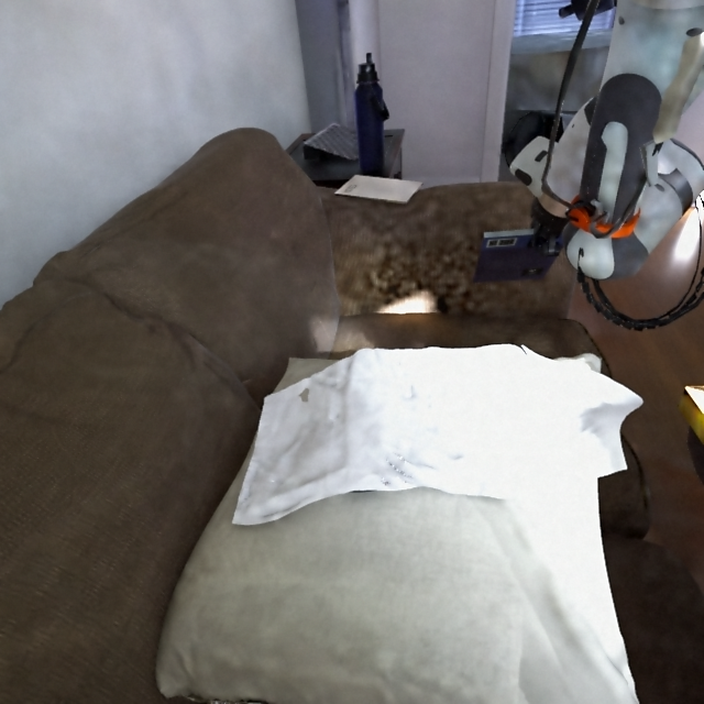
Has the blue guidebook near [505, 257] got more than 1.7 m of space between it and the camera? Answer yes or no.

no

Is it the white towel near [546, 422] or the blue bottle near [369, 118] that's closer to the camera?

the white towel

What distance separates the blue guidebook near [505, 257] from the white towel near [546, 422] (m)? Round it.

0.55 m

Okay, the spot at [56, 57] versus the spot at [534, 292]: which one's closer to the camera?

the spot at [56, 57]

